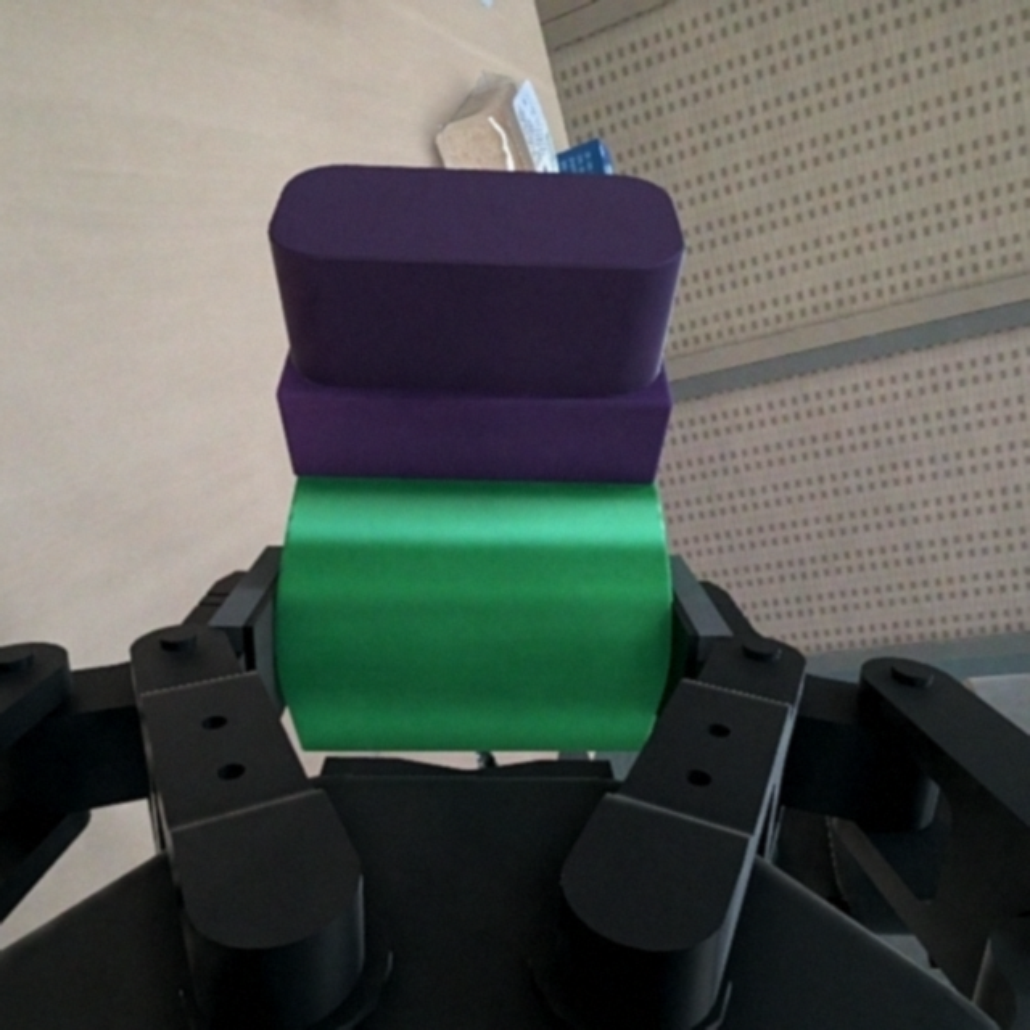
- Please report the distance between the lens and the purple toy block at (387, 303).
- 11.6 cm.
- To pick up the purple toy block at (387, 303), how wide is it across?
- 5.6 cm.
